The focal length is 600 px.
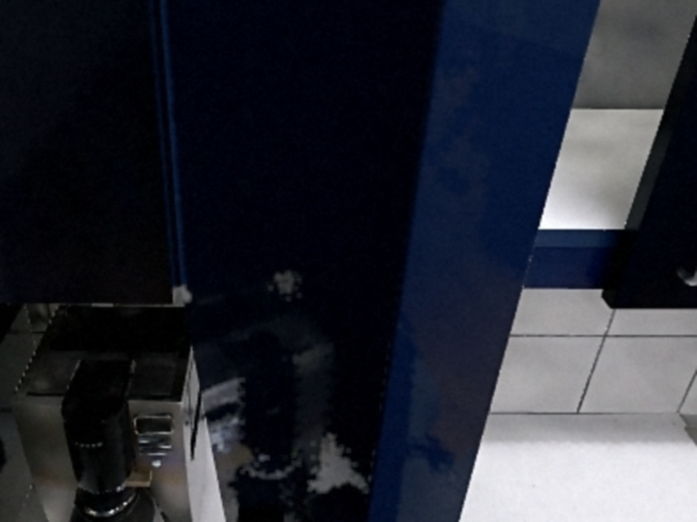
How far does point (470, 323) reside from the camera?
96 millimetres

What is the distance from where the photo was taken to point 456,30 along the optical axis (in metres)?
0.066

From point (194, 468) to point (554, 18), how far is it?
94.8 cm

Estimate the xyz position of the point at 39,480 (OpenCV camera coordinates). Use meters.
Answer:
(-0.426, 0.297, 0.810)

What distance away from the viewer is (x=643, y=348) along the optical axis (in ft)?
3.994

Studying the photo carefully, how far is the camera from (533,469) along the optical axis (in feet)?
3.884

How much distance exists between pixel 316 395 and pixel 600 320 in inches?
44.18

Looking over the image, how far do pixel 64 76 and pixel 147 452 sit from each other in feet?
1.730

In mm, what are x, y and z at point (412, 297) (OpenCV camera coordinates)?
(8, 4, 88)

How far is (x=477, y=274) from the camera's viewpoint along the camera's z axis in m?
0.090

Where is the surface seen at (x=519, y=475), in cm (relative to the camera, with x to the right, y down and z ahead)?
(29.4, 37.1, 117.1)

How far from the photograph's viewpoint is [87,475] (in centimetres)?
75.3

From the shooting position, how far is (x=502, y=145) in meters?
0.078

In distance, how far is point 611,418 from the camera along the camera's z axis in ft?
4.282

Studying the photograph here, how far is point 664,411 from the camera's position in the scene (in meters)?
1.327
